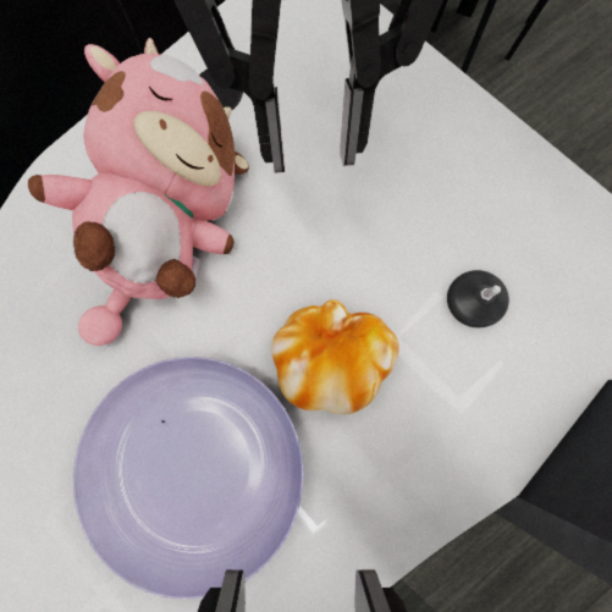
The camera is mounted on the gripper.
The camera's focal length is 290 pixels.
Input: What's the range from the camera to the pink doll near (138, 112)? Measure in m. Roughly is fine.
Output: 0.23 m
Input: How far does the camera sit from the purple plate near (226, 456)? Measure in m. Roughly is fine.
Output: 0.24 m
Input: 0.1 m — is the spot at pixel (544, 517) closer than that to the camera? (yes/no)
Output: no
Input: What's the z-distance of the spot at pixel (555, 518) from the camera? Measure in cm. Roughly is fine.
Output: 22 cm
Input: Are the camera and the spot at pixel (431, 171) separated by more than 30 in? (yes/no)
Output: no
